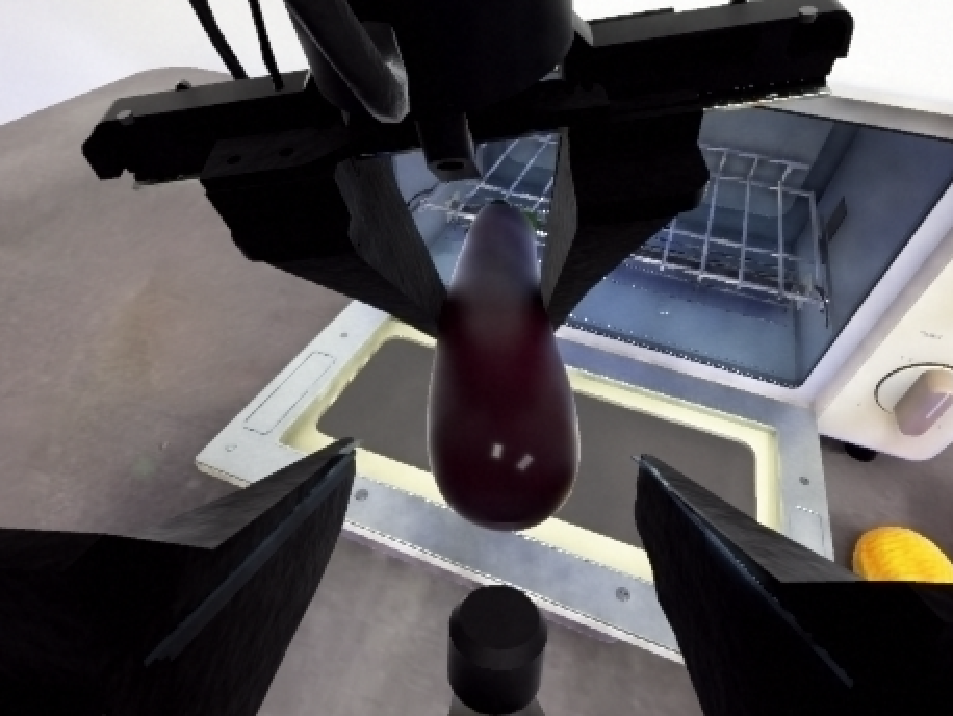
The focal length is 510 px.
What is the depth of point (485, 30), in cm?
8.7
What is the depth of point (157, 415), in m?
0.32
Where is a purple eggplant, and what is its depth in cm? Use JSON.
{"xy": [504, 471], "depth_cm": 11.8}
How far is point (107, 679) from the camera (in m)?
0.06
